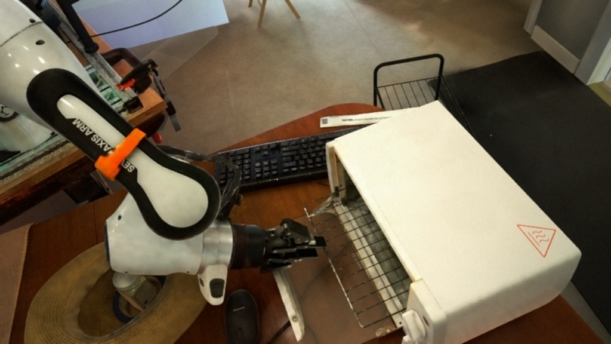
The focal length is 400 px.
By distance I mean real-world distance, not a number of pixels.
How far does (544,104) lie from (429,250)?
1.843 m

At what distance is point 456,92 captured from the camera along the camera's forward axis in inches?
85.28

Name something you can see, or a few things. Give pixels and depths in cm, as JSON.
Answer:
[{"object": "white toaster oven", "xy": [421, 175], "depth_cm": 64.3}, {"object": "black computer mouse", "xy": [239, 332], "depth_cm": 69.6}]

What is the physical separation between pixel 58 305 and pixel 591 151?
6.770 ft

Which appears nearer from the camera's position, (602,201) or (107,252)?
(107,252)

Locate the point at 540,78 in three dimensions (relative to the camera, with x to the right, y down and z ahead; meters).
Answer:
(1.248, -0.496, 2.149)

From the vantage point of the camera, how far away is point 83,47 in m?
1.186

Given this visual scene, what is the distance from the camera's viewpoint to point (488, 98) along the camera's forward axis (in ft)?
6.902

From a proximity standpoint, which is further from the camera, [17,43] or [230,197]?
[230,197]

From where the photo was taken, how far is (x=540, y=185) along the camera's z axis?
68.43 inches

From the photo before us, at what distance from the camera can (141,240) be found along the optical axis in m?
0.564

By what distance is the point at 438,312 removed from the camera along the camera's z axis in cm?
50.9

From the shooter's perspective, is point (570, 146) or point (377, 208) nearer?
point (377, 208)

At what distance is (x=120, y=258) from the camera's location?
55.5 cm

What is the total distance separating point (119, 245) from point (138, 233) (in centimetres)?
2.8

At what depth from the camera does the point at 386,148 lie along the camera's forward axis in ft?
2.260

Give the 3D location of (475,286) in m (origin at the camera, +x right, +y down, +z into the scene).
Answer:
(0.220, 0.148, 0.522)

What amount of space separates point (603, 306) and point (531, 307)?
108.8 cm
